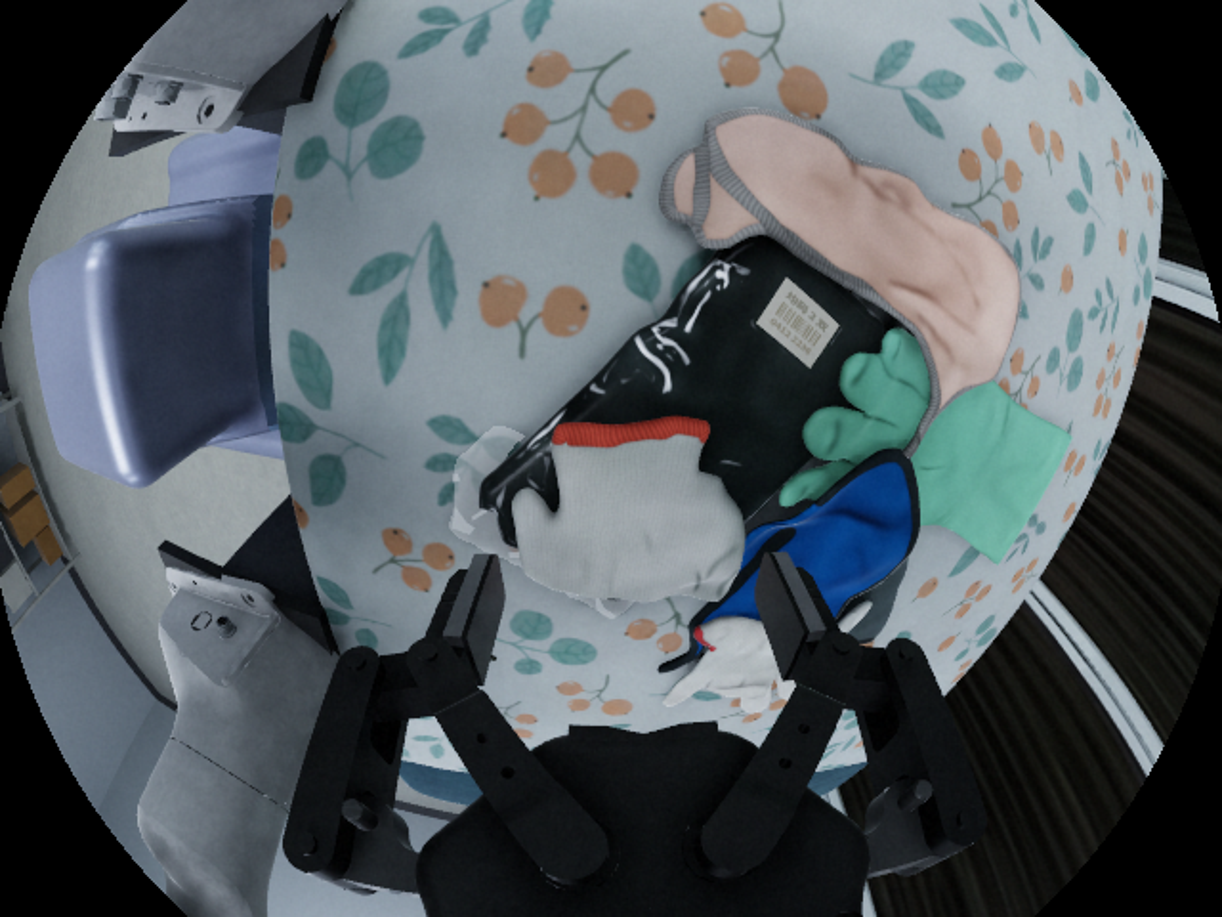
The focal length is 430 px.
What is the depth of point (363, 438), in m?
0.203
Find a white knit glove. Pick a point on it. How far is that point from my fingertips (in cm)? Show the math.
Where the fingertips would meet: pixel (631, 565), depth ≈ 14.0 cm
White knit glove: pixel (648, 495), depth ≈ 19.6 cm
Ahead = object depth − fingertip depth = 19.6 − 14.0 = 5.6 cm
Right of the fingertips ≈ 1.0 cm
Down from the fingertips ≈ -1.9 cm
Distance = √(ahead² + right² + down²) = √(5.6² + 1.0² + (-1.9)²) = 6.0 cm
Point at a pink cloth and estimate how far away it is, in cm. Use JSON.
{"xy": [800, 190], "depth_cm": 14.8}
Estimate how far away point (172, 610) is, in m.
0.219
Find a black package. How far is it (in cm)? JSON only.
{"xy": [736, 373], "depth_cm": 18.1}
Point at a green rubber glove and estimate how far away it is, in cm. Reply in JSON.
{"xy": [1011, 449], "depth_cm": 21.1}
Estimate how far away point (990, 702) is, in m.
0.529
